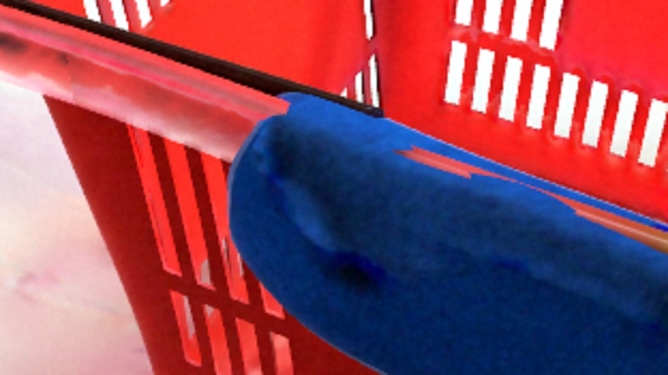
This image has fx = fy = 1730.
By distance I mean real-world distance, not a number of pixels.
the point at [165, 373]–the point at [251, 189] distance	9 inches.
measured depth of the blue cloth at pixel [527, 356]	19 inches.
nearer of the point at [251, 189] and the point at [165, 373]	The point at [251, 189].
